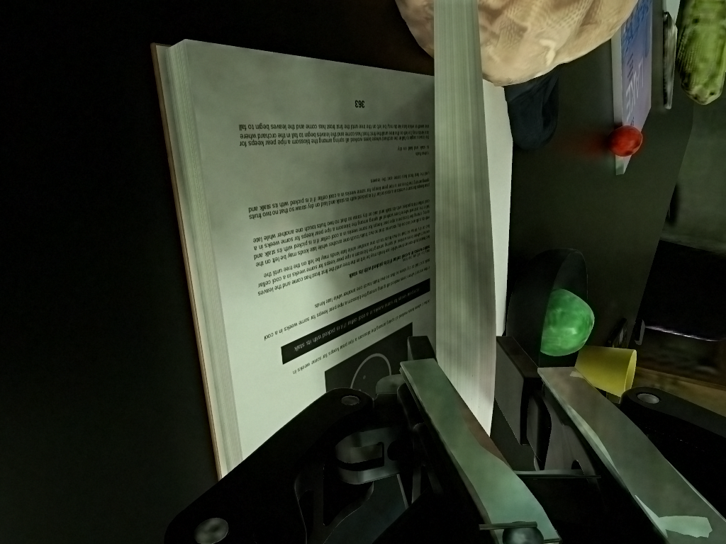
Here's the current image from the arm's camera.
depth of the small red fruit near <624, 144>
Depth: 69.7 cm.

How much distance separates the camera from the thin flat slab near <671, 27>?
Depth: 94.1 cm.

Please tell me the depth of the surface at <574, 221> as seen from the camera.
Roughly 64.6 cm.

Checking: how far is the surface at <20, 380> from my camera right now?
I'd estimate 15.8 cm.

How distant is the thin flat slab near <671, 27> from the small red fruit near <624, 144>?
Best guess: 45.9 cm.

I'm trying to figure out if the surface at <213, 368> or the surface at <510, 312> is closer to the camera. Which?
Closer: the surface at <213, 368>

